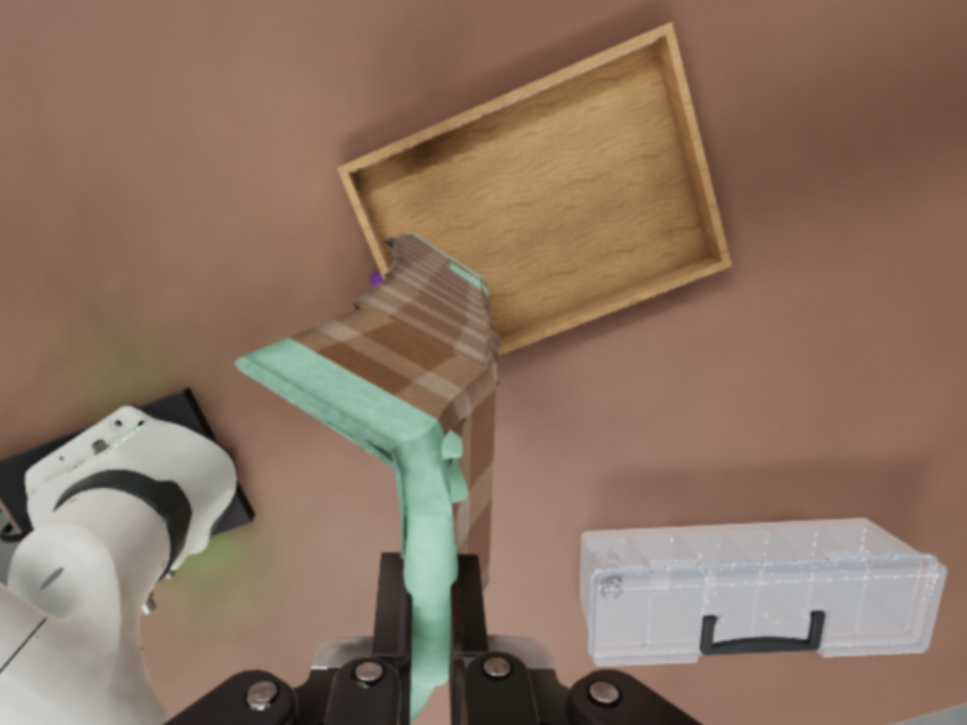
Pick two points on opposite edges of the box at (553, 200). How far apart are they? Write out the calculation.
True size ~ 33.0 cm
Edges: (378, 268), (702, 143)
Size in the image = sqrt((702 - 378)**2 + (268 - 143)**2) = 347 px
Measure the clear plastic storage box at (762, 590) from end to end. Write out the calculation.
True size ~ 37.1 cm
Edges: (579, 598), (944, 583)
Size in the image = sqrt((944 - 579)**2 + (598 - 583)**2) = 365 px
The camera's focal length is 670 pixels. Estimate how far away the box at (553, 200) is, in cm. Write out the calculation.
Depth = focal length * true size / size in the image = 670 * 33.0 / 347 = 63.7 cm
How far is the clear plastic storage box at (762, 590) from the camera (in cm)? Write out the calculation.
Depth = focal length * true size / size in the image = 670 * 37.1 / 365 = 68.1 cm
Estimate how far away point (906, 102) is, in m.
0.650
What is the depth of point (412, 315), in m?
0.262
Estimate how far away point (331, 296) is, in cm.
71.5
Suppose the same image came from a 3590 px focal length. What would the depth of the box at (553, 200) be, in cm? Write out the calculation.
Depth = focal length * true size / size in the image = 3590 * 33.0 / 347 = 341.4 cm
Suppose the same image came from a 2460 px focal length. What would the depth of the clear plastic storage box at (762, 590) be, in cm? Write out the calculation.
Depth = focal length * true size / size in the image = 2460 * 37.1 / 365 = 250.0 cm
